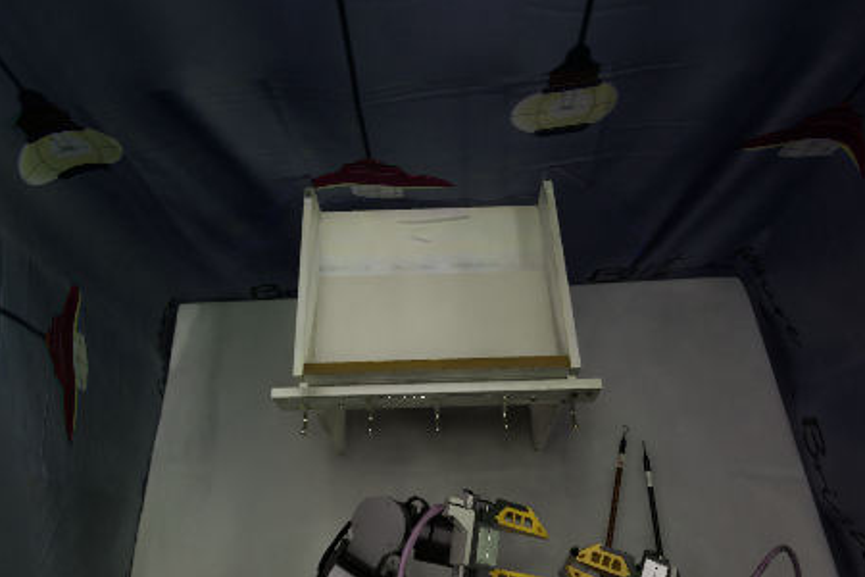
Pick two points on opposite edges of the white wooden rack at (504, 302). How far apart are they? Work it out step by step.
Actual size ≈ 32.5 cm
Edge pixels: (296, 322), (572, 315)
Size in the image = √((572 − 296)² + (322 − 315)²) = 276 px
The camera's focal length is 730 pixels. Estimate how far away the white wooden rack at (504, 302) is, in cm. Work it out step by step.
Depth = focal length × actual size ÷ size in the image = 730 × 32.5 ÷ 276 = 86.0 cm
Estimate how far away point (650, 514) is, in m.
1.101
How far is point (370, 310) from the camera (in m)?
0.956
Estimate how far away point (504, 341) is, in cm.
91.8
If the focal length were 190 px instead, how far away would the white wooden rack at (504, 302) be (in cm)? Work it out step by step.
Depth = focal length × actual size ÷ size in the image = 190 × 32.5 ÷ 276 = 22.4 cm
